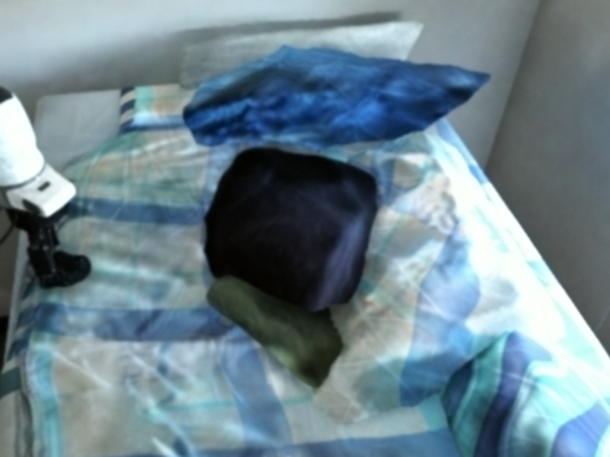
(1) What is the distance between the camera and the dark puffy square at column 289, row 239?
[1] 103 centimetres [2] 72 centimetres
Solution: 1
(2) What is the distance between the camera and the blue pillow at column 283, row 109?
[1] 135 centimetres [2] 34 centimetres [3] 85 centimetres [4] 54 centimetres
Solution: 1
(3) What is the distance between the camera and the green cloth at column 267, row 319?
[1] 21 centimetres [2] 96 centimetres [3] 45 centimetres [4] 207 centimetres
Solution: 2
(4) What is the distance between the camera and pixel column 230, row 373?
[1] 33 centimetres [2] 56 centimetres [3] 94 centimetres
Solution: 3
